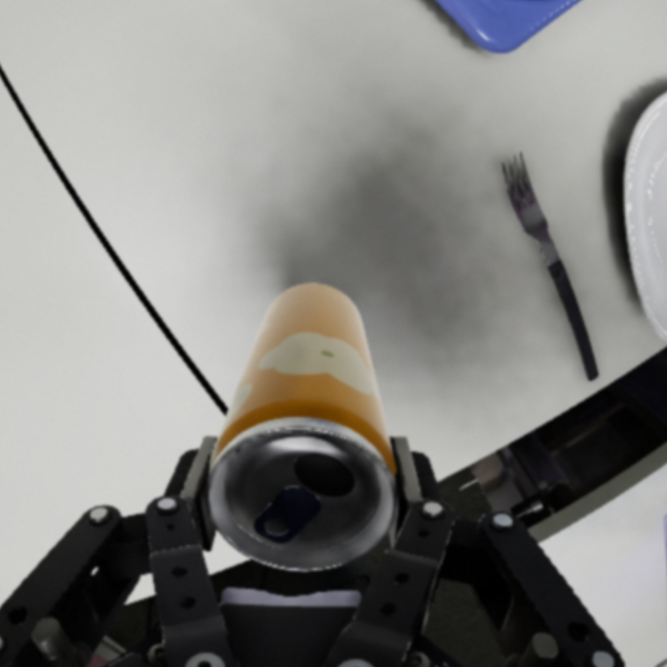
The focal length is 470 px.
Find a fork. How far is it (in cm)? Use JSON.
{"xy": [530, 222], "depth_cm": 30.2}
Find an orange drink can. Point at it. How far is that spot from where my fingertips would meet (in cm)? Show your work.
Where the fingertips would meet: pixel (305, 452), depth ≈ 16.7 cm
Orange drink can: pixel (324, 456), depth ≈ 12.7 cm
Ahead = object depth - fingertip depth = 12.7 - 16.7 = -4.0 cm
Right of the fingertips ≈ 0.7 cm
Down from the fingertips ≈ -0.7 cm
Distance = √(ahead² + right² + down²) = √((-4.0)² + 0.7² + (-0.7)²) = 4.1 cm
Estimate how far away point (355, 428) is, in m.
0.127
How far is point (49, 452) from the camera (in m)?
0.371
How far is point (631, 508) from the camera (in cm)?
38.9
